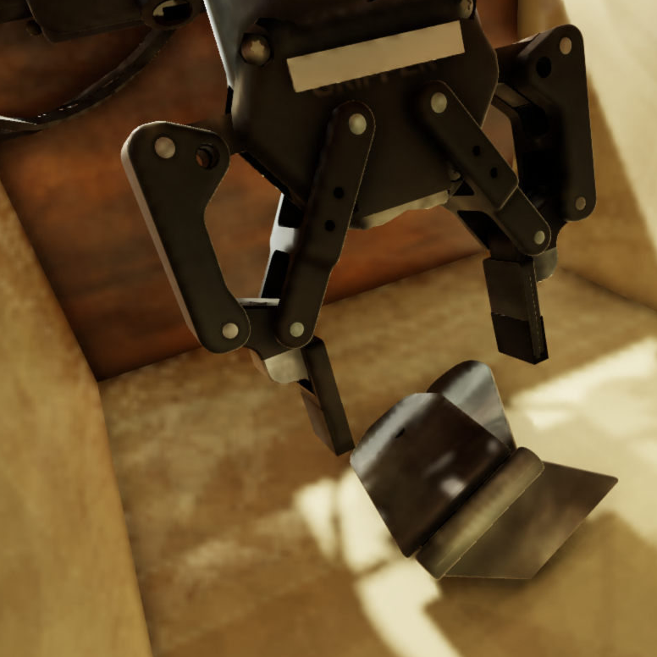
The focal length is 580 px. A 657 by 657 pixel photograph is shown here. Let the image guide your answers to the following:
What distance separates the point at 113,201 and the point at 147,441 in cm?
11.9

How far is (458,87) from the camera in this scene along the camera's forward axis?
174 mm

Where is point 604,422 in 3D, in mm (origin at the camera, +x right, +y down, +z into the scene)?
(119, 40, 240)

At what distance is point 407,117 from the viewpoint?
0.559 feet

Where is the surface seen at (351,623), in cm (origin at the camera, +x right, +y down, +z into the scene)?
(0.8, 9.5, 17.9)

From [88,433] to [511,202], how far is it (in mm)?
180

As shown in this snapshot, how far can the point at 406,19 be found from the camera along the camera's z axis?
6.48 inches

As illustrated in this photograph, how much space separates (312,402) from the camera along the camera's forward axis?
0.186m

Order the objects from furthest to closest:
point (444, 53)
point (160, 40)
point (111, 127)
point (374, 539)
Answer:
point (111, 127) → point (160, 40) → point (374, 539) → point (444, 53)

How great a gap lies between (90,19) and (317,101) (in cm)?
11.2

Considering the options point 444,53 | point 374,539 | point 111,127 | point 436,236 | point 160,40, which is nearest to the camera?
point 444,53

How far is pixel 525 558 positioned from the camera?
0.175 metres

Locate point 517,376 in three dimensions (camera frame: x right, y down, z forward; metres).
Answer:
(0.093, 0.024, 0.277)

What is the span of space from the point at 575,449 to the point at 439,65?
15.4cm

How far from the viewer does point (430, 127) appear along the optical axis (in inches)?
6.59

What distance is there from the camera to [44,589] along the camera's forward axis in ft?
0.361

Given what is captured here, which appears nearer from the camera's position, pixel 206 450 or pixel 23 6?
pixel 23 6

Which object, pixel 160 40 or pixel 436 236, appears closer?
pixel 160 40

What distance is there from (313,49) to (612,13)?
204 millimetres

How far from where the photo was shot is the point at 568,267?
36.2cm

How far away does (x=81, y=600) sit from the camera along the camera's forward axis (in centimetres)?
13.1

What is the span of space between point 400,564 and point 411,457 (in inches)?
1.48

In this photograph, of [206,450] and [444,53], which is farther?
[206,450]
